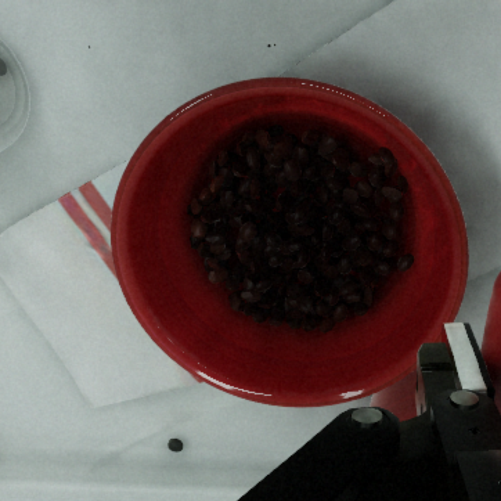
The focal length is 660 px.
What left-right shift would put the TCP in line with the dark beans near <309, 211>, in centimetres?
Close to 6.2 cm to the left.
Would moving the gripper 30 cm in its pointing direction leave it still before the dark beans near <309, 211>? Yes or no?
no
